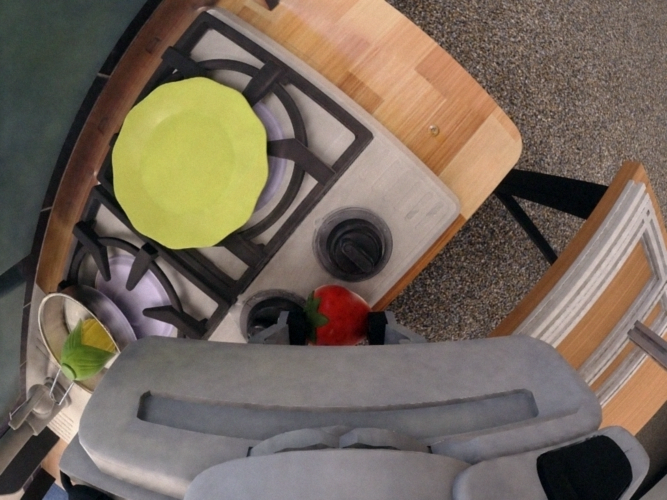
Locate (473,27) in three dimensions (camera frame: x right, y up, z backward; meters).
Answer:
(0.352, 0.561, -0.588)

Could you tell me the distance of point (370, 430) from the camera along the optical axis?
2.76 inches

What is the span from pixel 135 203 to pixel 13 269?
0.517ft

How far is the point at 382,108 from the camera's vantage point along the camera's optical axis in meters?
0.18

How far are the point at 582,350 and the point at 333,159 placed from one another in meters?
0.32

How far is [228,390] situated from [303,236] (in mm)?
114

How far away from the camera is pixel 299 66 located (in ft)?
0.53

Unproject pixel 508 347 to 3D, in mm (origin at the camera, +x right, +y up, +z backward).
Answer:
(77, -43, -118)

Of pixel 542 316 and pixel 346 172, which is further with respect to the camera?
pixel 542 316

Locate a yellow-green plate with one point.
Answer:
(202, 187)

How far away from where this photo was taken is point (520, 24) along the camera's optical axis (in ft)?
1.88

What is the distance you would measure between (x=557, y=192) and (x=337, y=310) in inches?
13.81

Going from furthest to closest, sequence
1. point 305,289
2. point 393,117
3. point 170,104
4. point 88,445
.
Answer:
1. point 305,289
2. point 393,117
3. point 170,104
4. point 88,445

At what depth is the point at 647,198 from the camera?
0.18 metres

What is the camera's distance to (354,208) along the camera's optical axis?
0.19 meters

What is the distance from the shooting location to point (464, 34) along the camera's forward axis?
59.6 centimetres

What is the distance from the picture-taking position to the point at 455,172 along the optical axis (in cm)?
19.4

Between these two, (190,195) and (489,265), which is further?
(489,265)

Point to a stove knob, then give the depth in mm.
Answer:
[355, 238], 180 mm
